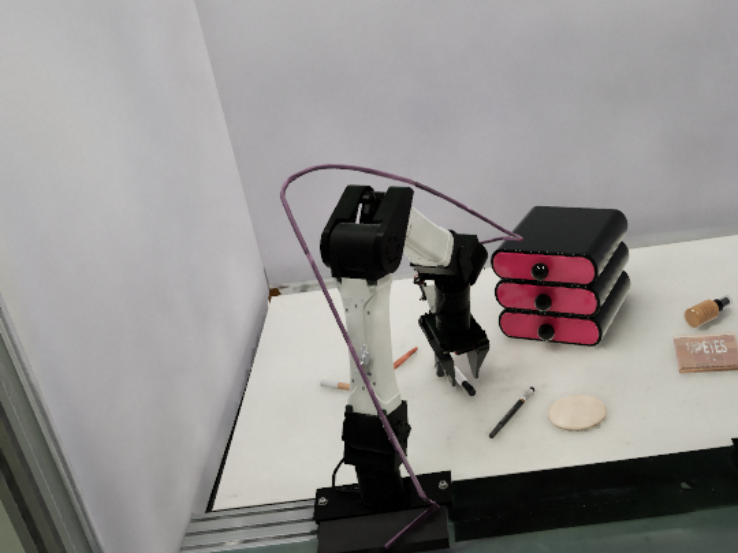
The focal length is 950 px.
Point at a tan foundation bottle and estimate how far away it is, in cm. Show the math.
Pixel: (709, 309)
Opposite edges: (684, 321), (722, 303)
Size in pixels = √((722 - 684)² + (321 - 303)²) = 42 px
Physical size ≈ 7.6 cm
Depth = focal length × physical size / size in pixels = 950 × 7.6 / 42 = 171.9 cm
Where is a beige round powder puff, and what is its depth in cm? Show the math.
Pixel: (582, 407)
Opposite edges: (548, 412), (606, 412)
Size in pixels = 606 - 548 = 58 px
Physical size ≈ 9.2 cm
Depth = focal length × physical size / size in pixels = 950 × 9.2 / 58 = 150.7 cm
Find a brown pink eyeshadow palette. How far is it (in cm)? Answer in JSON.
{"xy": [718, 346], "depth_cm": 161.8}
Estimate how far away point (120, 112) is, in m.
1.355
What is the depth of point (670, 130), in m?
1.927
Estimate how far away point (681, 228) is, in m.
2.034
